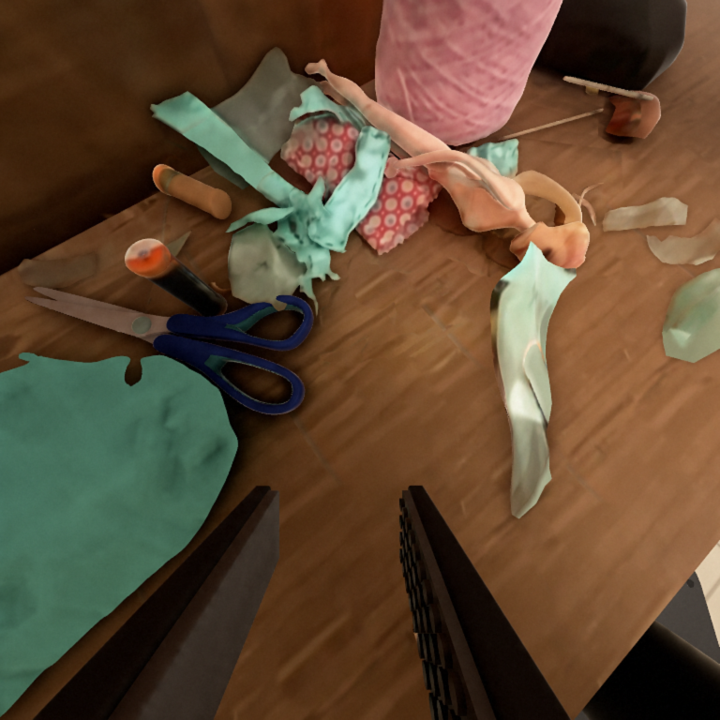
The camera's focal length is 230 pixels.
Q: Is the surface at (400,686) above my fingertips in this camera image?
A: nope
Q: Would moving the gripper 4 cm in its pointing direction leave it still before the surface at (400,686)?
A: yep
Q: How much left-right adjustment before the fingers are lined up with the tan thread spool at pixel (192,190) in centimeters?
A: 12.5 to the left
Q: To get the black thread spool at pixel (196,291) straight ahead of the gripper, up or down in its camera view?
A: up
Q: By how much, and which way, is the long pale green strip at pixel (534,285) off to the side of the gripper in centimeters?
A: 10.6 to the right
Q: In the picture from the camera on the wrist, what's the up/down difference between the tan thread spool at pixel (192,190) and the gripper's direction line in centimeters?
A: 18.0 up
